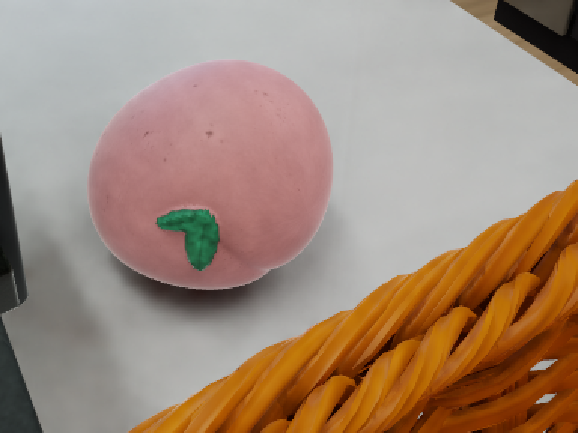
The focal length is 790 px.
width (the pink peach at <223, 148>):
7 cm
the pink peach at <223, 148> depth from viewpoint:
19 cm
